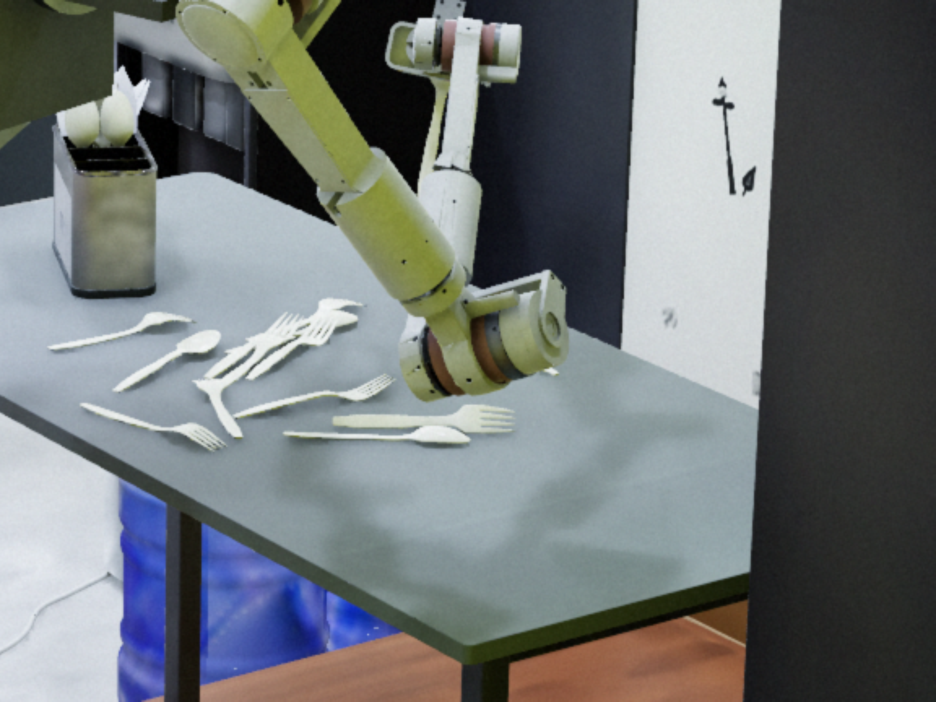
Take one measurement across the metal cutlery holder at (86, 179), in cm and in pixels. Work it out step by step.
Physical size ≈ 16.0 cm
Opposite edges: (104, 146), (104, 298)
Apparent size = 298 - 146 = 152 px
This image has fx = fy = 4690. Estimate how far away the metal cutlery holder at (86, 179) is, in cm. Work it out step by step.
Distance = focal length × physical size / apparent size = 4690 × 16.0 / 152 = 493.7 cm
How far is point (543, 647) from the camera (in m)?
3.93
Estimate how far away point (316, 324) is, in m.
4.56
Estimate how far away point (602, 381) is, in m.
4.45
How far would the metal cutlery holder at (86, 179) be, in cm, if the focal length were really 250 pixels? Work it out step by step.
Distance = focal length × physical size / apparent size = 250 × 16.0 / 152 = 26.3 cm
